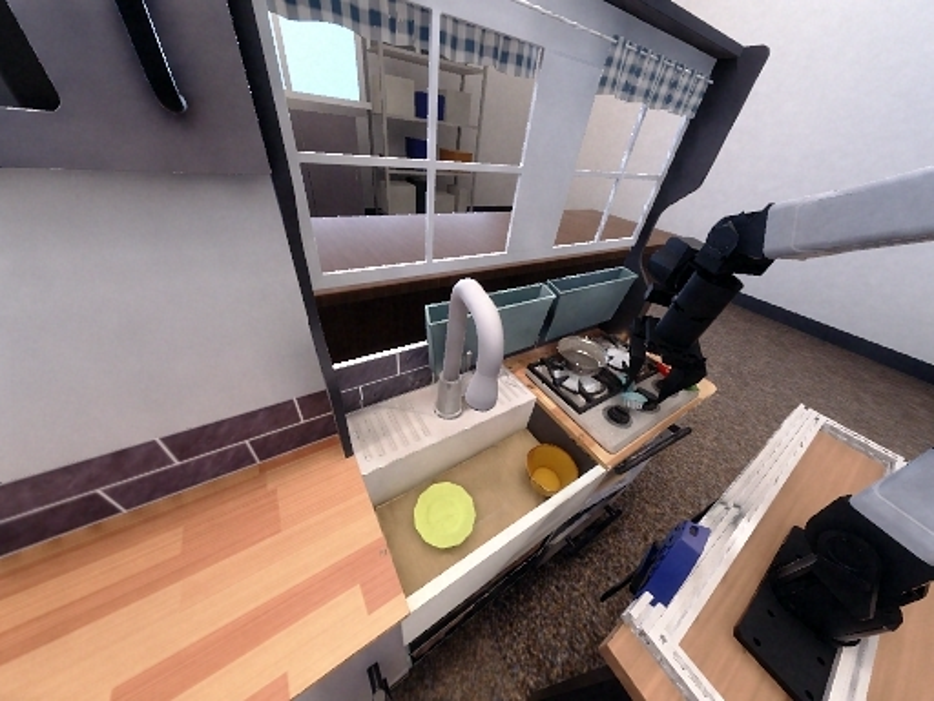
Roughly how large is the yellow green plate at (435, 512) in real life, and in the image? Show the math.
True size ≈ 9.3 cm
Edge pixels: (414, 514), (476, 514)
Size in pixels = 476 − 414 = 62 px
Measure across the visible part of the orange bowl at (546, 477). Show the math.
True size ≈ 7.9 cm
Edge pixels: (529, 478), (570, 457)
Size in pixels = √((570 − 529)² + (478 − 457)²) = 46 px
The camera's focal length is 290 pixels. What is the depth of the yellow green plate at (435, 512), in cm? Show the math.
Distance from the camera = focal length × true size ÷ size in pixels = 290 × 9.3 ÷ 62 = 43.5 cm
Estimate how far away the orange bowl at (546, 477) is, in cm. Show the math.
Distance from the camera = focal length × true size ÷ size in pixels = 290 × 7.9 ÷ 46 = 49.8 cm
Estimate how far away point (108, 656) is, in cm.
24.5
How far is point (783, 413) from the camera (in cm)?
138.1
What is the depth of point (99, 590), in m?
0.276
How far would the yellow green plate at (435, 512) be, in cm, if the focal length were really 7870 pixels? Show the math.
Distance from the camera = focal length × true size ÷ size in pixels = 7870 × 9.3 ÷ 62 = 1180.5 cm
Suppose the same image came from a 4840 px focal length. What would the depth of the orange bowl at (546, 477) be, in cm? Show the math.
Distance from the camera = focal length × true size ÷ size in pixels = 4840 × 7.9 ÷ 46 = 831.2 cm
